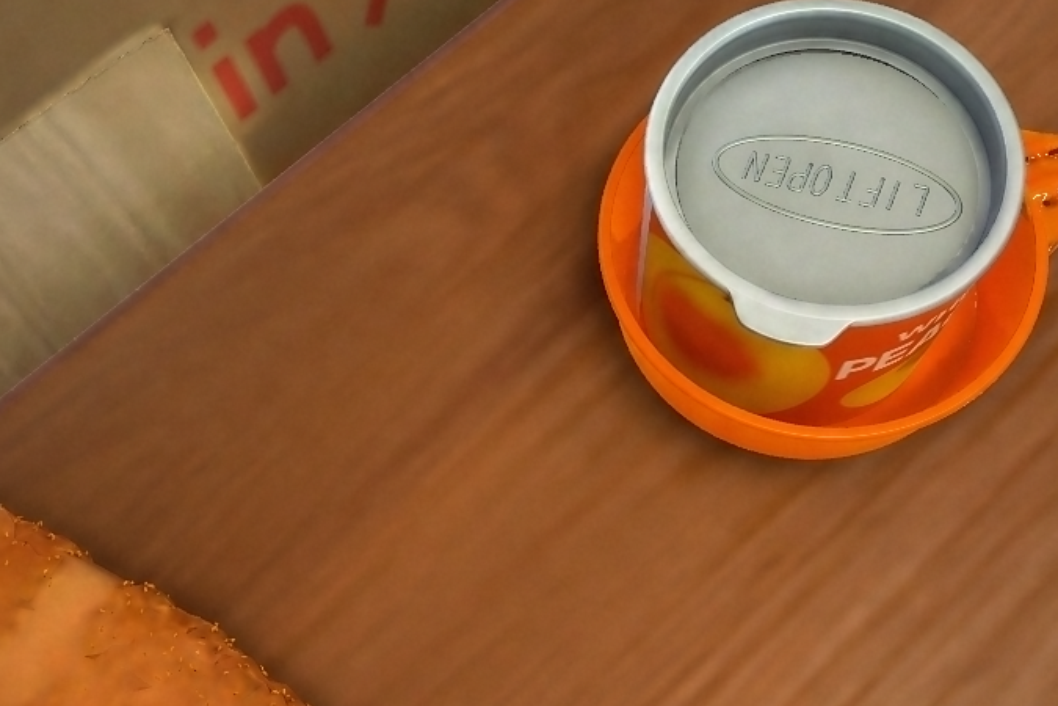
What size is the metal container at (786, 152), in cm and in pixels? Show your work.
True span ≈ 6.6 cm
Edges: (660, 222), (1009, 102)
Span in pixels = √((1009 − 660)² + (222 − 102)²) = 369 px
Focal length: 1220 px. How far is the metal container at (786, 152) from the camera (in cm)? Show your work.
Depth = focal length × true span ÷ span in pixels = 1220 × 6.6 ÷ 369 = 21.8 cm
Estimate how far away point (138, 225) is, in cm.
31.7
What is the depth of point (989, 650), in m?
0.246
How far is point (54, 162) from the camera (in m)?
0.288
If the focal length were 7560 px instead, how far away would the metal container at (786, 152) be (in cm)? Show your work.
Depth = focal length × true span ÷ span in pixels = 7560 × 6.6 ÷ 369 = 135.2 cm
